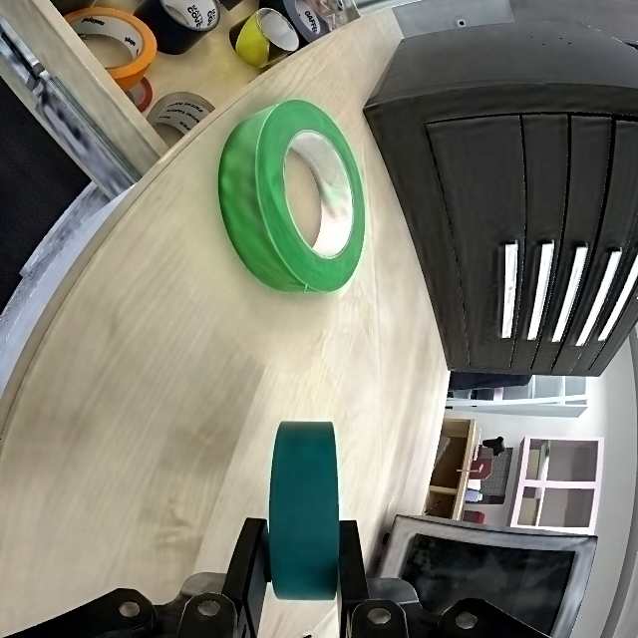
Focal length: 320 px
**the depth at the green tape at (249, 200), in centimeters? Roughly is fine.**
13 cm

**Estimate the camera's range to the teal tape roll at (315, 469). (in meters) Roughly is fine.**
0.09 m

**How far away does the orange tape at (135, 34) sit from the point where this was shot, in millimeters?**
170 mm

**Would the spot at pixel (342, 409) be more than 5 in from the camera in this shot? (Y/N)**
Y

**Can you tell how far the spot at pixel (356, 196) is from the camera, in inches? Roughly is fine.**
8 in

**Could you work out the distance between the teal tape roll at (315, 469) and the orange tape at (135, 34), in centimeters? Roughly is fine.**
35 cm

